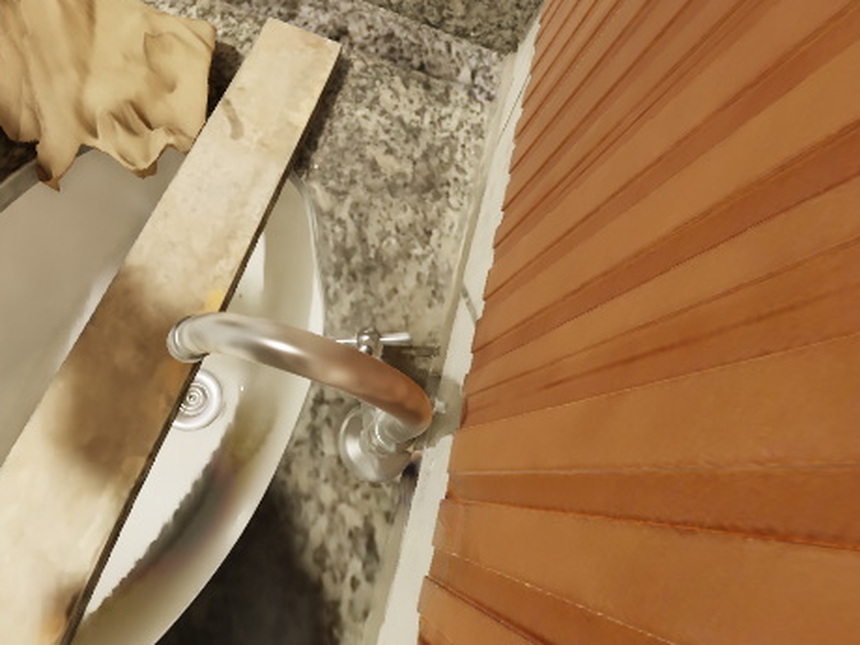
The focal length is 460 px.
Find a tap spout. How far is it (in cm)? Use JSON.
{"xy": [397, 395], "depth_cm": 16.7}
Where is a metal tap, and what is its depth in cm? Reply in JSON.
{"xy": [361, 445], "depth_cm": 30.0}
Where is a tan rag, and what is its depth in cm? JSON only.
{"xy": [45, 23], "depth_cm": 32.4}
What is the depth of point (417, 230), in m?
0.384
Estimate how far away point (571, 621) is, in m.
0.125
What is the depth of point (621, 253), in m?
0.159
